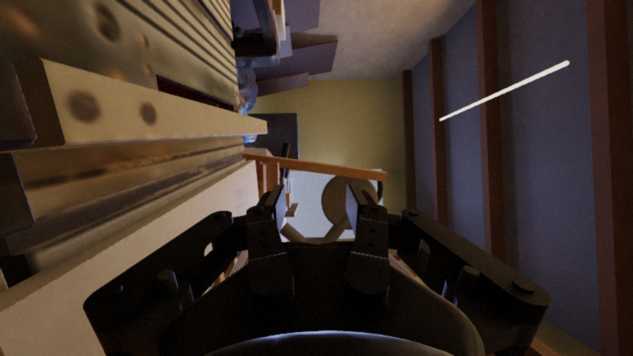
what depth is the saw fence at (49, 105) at Somewhere near 69 millimetres.
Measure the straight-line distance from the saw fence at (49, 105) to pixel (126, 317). Roughly 72 millimetres.
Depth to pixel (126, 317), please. About 62 millimetres from the camera.
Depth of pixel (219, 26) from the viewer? Depth: 369 millimetres.
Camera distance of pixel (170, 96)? Roughly 129 millimetres.
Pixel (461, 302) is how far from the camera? 68 millimetres.
